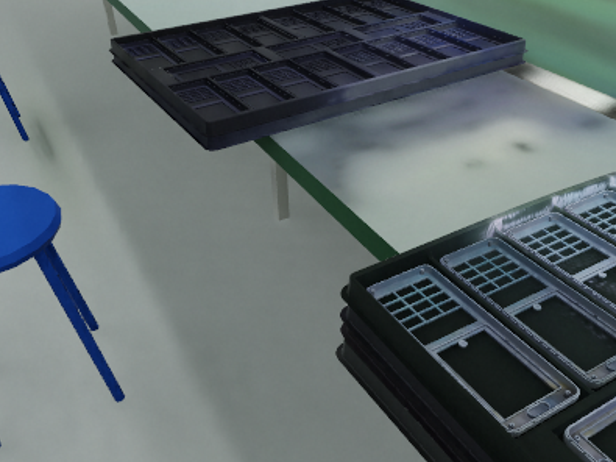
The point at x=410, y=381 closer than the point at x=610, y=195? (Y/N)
Y

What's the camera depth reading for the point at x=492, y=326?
35.0 cm

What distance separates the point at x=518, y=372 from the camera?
32.3 cm

